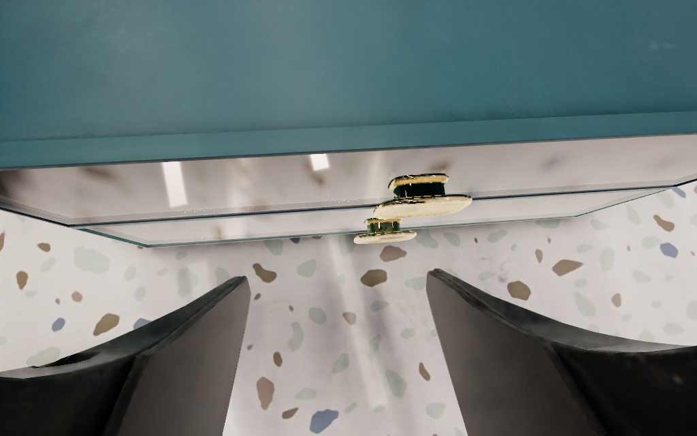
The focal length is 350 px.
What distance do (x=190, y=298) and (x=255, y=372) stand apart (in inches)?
2.76

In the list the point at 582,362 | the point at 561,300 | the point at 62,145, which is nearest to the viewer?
the point at 582,362

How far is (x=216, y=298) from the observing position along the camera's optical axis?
0.372ft

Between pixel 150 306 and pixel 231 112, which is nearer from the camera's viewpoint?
pixel 231 112

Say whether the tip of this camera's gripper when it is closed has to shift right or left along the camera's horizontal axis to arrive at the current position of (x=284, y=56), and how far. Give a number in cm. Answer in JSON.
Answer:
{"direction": "left", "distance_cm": 1.7}

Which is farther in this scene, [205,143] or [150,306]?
[150,306]

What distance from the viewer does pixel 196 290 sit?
0.250m

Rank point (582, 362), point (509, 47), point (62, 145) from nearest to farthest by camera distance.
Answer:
point (582, 362), point (62, 145), point (509, 47)

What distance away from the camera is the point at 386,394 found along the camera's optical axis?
0.246m

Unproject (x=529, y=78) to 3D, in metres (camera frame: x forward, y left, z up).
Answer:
(0.121, -0.063, 0.048)

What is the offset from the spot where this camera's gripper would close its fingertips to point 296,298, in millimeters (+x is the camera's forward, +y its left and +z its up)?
(112, 34, -39)

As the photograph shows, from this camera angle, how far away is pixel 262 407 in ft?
0.780

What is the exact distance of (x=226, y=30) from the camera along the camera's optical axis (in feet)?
0.379

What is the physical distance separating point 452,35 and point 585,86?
0.049 m

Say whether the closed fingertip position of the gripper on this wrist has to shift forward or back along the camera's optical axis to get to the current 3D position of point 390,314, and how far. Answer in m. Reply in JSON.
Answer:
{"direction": "forward", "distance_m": 0.114}

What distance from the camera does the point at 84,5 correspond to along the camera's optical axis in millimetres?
113

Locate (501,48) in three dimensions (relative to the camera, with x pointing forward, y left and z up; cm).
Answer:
(12.2, -5.4, 6.0)

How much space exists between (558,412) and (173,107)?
0.410ft

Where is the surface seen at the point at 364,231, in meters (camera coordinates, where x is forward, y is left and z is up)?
(0.260, -0.012, -0.010)

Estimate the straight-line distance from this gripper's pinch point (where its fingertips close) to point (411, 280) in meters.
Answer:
0.134

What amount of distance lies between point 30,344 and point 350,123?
0.272 metres

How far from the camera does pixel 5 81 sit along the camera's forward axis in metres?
0.106

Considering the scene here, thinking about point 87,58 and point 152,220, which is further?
point 152,220

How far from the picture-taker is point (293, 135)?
106 mm

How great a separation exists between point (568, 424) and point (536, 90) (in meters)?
0.102

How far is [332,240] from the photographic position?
265mm

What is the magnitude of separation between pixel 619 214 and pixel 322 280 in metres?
0.250
